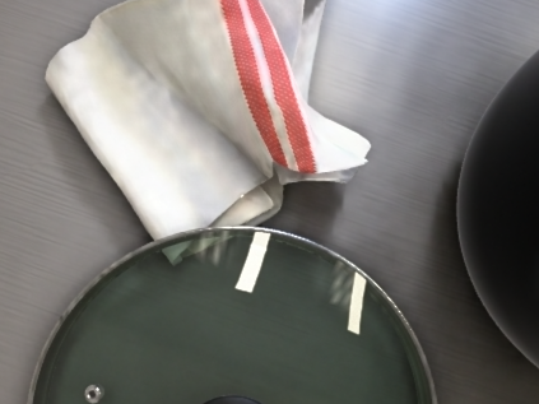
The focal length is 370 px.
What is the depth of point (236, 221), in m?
0.238
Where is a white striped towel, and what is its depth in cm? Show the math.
Position in the image: (219, 151)
Edge pixels: (105, 169), (322, 19)
Span in the image = √((322 - 105)² + (169 - 19)²) = 264 px
Physical span ≈ 16.8 cm
Depth = focal length × physical span / span in the image = 370 × 16.8 / 264 = 23.5 cm
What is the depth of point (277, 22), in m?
0.222
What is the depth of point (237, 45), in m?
0.188
